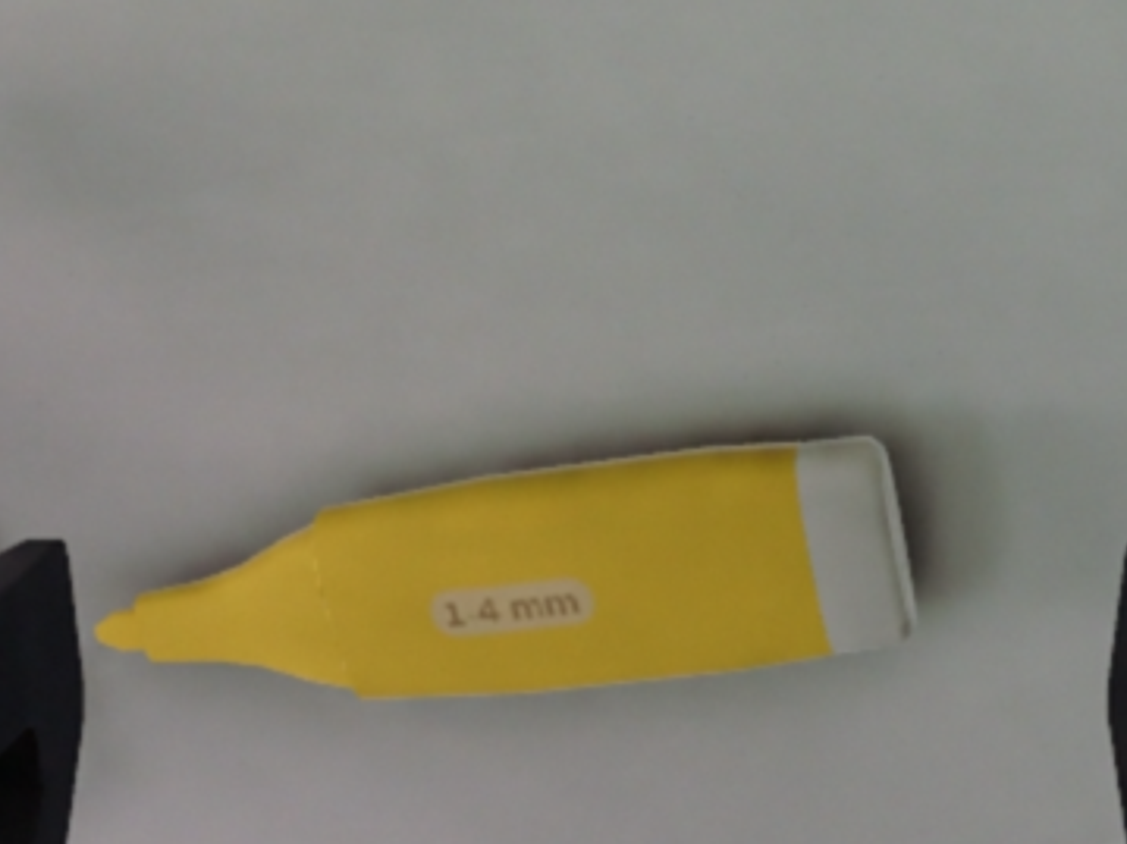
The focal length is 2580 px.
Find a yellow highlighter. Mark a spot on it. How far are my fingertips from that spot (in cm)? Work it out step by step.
Where the fingertips would meet: at (596, 617), depth ≈ 17.8 cm
Yellow highlighter: at (550, 610), depth ≈ 30.4 cm
Forward = object depth - fingertip depth = 30.4 - 17.8 = 12.6 cm
Right of the fingertips ≈ -0.4 cm
Down from the fingertips ≈ 0.5 cm
Total distance = sqrt(forward^2 + right^2 + down^2) = sqrt(12.6^2 + (-0.4)^2 + 0.5^2) = 12.6 cm
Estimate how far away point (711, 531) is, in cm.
29.6
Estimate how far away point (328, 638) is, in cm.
31.4
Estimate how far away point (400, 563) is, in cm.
30.6
